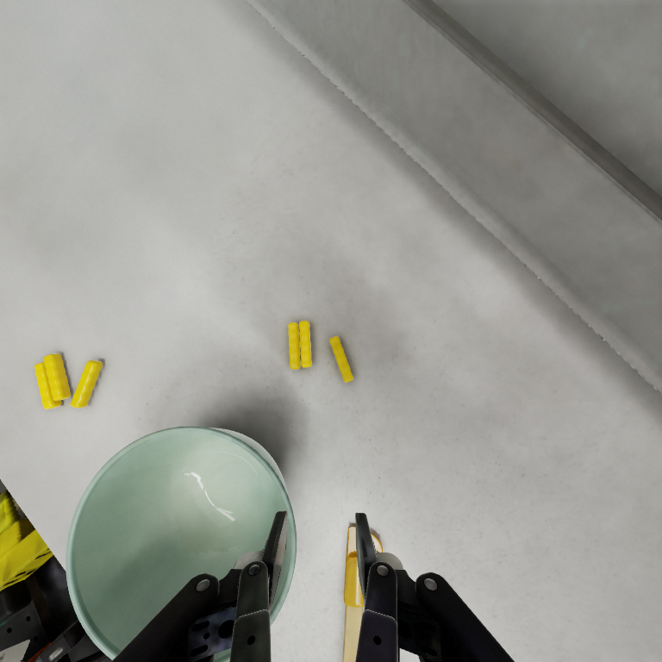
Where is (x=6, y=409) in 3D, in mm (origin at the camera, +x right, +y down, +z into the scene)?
(-369, 90, 267)

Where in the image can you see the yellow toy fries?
(62, 386)

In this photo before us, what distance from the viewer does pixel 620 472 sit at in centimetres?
25.6

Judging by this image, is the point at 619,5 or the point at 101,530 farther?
the point at 101,530

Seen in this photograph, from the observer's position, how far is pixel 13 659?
25.5 cm

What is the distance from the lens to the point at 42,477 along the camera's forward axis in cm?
25.8

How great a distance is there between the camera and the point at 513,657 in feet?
0.78

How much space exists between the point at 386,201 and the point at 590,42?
0.17 metres

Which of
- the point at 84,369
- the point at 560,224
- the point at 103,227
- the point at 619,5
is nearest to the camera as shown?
the point at 619,5

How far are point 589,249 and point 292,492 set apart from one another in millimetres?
391

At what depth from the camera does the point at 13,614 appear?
0.27 metres

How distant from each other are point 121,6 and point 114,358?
0.49 m

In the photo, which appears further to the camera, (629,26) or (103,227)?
(103,227)

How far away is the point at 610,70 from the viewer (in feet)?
0.53

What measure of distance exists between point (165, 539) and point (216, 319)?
0.718 feet

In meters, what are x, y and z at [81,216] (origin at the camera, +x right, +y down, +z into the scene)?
(-0.311, -0.142, 0.292)

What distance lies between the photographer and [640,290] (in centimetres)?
22.2

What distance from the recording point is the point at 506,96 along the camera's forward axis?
7.79 inches
